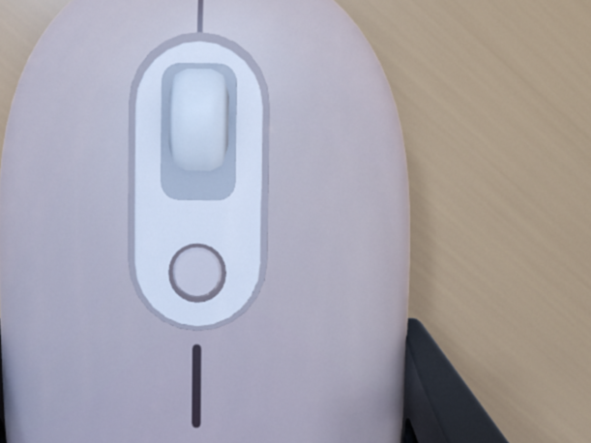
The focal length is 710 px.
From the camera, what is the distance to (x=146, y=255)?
3.66 inches

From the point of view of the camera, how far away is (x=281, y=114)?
9.4 centimetres

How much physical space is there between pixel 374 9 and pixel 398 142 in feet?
0.211

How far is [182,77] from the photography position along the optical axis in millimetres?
92

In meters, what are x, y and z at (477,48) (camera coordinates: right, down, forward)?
(0.039, -0.037, 0.157)

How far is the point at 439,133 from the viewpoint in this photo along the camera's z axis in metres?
0.159

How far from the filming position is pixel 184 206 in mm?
93

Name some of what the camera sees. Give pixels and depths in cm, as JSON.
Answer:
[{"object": "pink computer mouse", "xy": [230, 339], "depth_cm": 9.4}]

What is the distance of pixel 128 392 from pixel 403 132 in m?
0.090

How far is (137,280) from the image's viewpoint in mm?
93

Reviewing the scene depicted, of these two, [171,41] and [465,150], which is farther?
[465,150]

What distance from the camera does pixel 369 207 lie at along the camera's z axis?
0.319 ft

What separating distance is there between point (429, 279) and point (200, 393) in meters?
0.082

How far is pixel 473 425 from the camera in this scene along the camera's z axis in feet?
0.279

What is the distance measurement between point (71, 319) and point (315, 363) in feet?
0.110

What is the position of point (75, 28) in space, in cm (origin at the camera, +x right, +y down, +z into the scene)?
(-2.9, -2.6, 9.5)

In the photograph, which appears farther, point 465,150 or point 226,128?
point 465,150
